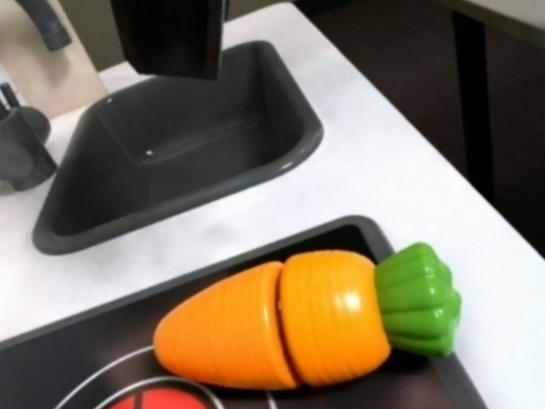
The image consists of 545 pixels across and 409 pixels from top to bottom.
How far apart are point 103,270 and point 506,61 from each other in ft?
4.99

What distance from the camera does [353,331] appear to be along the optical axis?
0.12m

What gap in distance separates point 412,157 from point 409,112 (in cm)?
124.1

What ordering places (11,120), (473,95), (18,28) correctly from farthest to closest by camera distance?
(473,95), (18,28), (11,120)

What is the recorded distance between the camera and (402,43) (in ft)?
5.99

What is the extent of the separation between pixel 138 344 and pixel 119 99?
1.056ft

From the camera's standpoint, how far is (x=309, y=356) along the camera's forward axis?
12.2cm

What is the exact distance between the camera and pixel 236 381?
0.438ft

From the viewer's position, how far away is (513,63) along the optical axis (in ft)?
4.72

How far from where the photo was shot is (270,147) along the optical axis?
0.41 m

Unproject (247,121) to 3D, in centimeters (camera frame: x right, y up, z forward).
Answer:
(-2.3, 7.7, 46.5)

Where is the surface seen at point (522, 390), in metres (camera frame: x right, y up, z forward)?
(0.066, -0.049, 0.128)

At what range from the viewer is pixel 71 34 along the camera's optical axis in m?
0.44

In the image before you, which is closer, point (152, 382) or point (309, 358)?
point (309, 358)

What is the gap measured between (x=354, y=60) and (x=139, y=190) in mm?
1569

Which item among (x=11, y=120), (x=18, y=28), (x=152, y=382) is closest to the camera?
(x=152, y=382)

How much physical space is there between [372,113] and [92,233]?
0.17m

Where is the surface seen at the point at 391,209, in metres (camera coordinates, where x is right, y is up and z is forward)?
(0.050, -0.002, 0.205)

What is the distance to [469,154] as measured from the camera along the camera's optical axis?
3.124 ft

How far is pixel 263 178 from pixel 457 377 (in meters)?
0.15

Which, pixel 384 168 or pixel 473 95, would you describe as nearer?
pixel 384 168

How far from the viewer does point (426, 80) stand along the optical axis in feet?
5.02

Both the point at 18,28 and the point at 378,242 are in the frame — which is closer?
the point at 378,242
